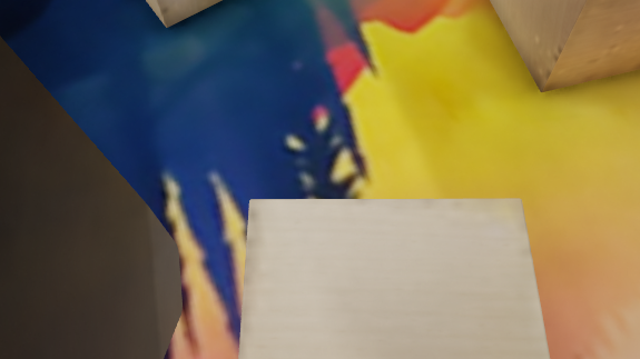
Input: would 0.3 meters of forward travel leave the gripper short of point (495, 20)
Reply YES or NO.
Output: NO
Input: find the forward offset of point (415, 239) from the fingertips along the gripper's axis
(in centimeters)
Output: 3.3
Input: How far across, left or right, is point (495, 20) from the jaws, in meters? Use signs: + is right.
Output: +0.052
